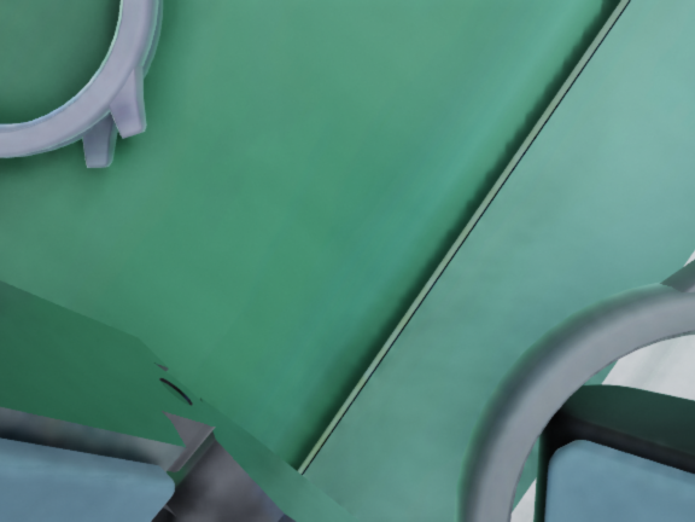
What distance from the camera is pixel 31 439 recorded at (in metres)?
0.07

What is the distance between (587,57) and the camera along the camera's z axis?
0.582 ft

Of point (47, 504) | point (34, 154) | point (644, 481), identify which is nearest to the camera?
point (47, 504)

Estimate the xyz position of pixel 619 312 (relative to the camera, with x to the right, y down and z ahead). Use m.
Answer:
(0.027, 0.005, 0.109)

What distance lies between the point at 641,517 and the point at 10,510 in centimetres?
5.7

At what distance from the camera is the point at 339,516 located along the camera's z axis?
114 mm

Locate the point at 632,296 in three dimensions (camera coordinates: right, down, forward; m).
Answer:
(0.029, 0.004, 0.112)

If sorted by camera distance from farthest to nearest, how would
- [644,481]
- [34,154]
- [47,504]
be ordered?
[34,154]
[644,481]
[47,504]

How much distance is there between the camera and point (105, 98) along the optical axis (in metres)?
0.16

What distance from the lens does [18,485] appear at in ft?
0.22

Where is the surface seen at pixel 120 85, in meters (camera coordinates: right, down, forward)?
(-0.034, -0.026, 0.164)

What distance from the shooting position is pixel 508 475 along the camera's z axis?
0.11 metres

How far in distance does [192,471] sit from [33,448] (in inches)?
1.35

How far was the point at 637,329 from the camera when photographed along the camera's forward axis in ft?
0.35

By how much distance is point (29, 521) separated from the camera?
0.07m

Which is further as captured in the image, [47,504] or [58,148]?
[58,148]

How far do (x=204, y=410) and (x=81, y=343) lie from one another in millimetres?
17

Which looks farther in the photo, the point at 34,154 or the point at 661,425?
the point at 34,154

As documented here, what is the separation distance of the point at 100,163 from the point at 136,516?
4.04 inches

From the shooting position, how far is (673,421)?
0.11 m

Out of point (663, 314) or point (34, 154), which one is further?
point (34, 154)

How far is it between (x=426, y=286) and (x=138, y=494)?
0.11 m

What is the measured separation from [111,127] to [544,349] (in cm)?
9.2
